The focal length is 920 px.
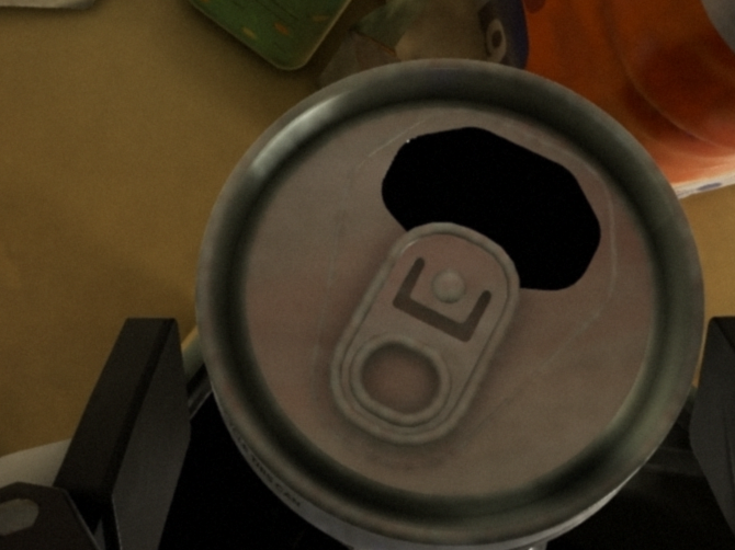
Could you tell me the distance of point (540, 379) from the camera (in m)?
0.097

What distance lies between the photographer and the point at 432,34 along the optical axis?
418 mm

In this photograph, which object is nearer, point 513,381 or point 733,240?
point 513,381

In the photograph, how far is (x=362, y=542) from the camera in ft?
0.329

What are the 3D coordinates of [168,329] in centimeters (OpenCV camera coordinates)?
(-2.6, 0.7, 12.2)

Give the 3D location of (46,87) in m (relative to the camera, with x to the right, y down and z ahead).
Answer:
(-0.171, -0.100, 0.495)

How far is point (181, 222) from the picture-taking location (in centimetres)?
50.9

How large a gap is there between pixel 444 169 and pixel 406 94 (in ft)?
0.050

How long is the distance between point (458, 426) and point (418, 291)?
0.015 meters

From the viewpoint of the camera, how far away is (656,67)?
31.8cm

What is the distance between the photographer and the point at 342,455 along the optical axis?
95 millimetres

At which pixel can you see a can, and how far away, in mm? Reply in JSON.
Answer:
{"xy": [473, 249], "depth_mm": 101}

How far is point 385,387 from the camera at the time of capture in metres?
0.097

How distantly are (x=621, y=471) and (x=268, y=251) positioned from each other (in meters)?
0.044

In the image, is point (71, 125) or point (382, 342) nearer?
point (382, 342)

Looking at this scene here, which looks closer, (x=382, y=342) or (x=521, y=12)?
(x=382, y=342)

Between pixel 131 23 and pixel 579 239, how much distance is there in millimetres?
443

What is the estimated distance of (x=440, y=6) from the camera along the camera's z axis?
1.374ft
